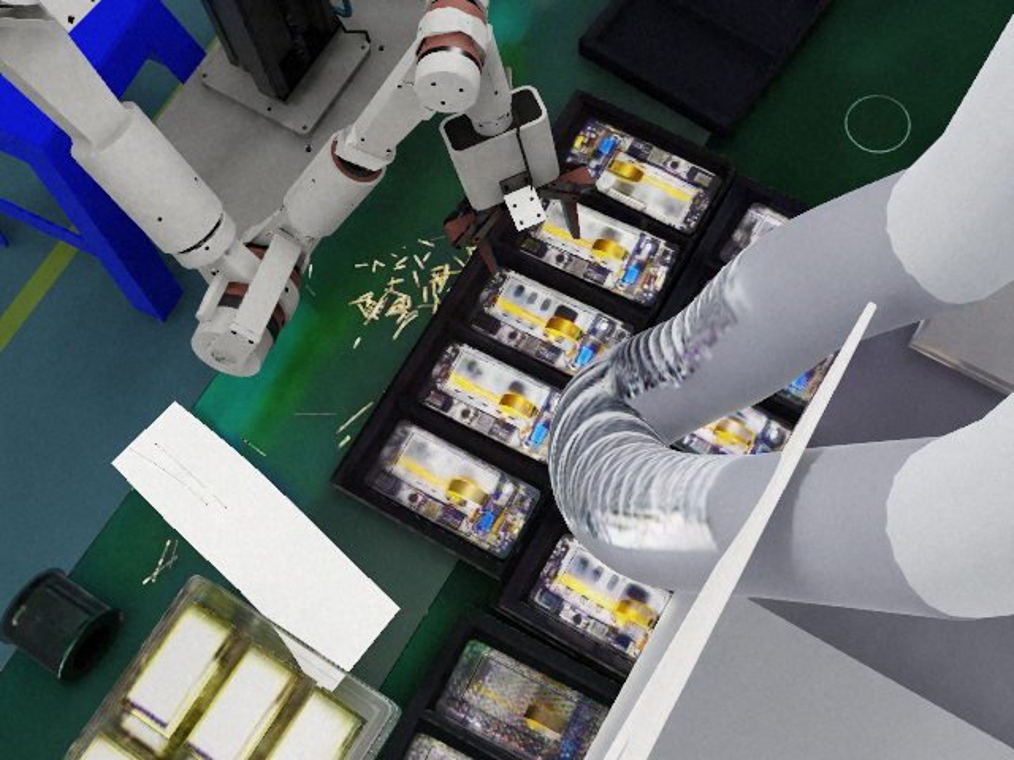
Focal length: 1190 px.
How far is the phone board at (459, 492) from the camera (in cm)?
115.3
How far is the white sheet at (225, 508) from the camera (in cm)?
120.5
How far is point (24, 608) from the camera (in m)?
1.059
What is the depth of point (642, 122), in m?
1.239
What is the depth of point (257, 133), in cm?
166.0
